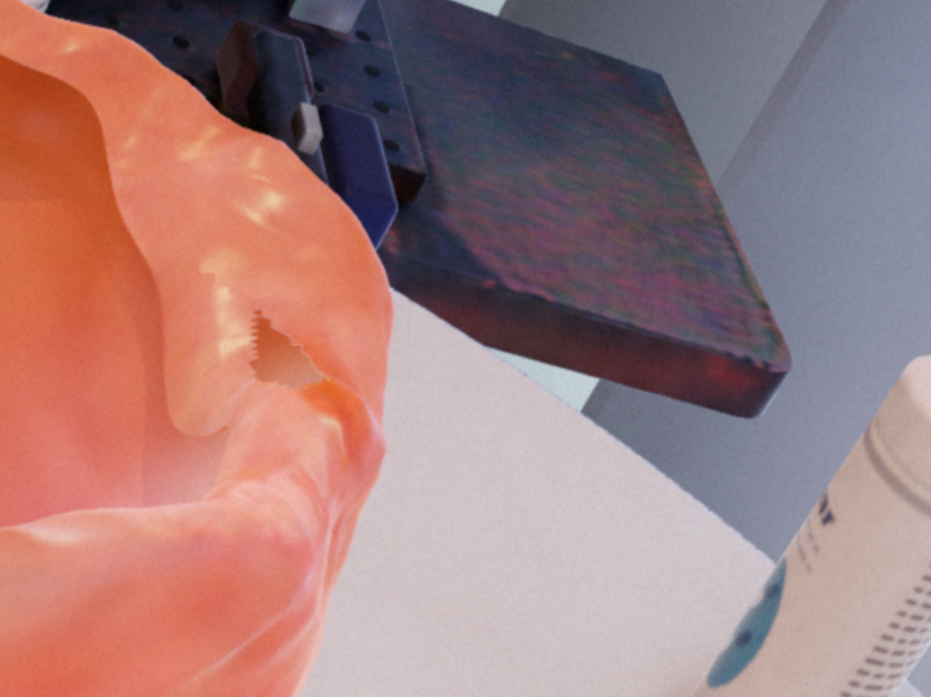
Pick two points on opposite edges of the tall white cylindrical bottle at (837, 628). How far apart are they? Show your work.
Real size ≈ 4.1 cm
Edges: (766, 580), (907, 676)
Apparent size = √((907 − 766)² + (676 − 580)²) = 171 px
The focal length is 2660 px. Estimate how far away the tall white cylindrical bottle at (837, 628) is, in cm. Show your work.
Depth = focal length × real size / apparent size = 2660 × 4.1 / 171 = 63.8 cm
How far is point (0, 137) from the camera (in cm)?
49.8
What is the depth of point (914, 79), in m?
2.325
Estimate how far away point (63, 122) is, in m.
0.500
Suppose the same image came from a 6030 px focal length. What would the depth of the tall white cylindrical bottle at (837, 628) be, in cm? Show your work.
Depth = focal length × real size / apparent size = 6030 × 4.1 / 171 = 144.6 cm
